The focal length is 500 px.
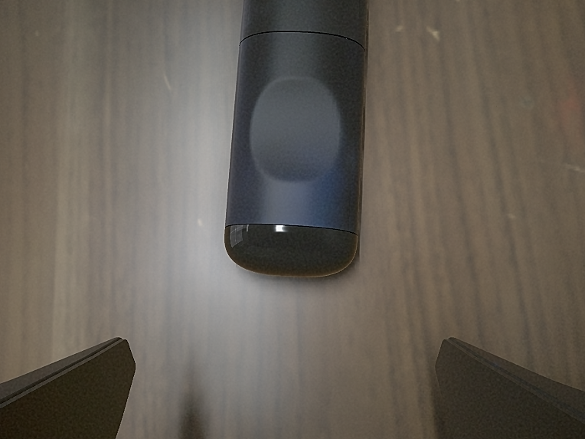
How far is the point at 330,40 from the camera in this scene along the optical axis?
15.4 centimetres

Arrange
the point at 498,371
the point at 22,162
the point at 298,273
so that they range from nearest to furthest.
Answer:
1. the point at 498,371
2. the point at 298,273
3. the point at 22,162

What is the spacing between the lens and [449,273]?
16.3cm

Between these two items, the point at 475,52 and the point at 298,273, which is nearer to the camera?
the point at 298,273

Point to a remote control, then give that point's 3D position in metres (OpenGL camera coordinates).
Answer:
[322,120], at (0.009, 0.030, -0.152)

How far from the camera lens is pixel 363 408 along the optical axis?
0.515ft

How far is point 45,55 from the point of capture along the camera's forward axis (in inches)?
7.01

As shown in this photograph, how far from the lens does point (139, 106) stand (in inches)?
6.86

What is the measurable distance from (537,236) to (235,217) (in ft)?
0.324

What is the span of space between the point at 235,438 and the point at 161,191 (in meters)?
0.083

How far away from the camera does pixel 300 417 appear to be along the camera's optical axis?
0.515ft

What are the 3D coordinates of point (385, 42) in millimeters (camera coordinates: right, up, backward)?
(33, 62, -176)

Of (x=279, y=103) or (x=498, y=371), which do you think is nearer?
(x=498, y=371)

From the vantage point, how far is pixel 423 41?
176 mm

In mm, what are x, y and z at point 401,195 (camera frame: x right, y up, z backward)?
(36, 8, -168)

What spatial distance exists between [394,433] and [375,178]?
81 millimetres

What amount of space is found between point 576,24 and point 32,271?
0.204 metres

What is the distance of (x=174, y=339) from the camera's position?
0.530 ft
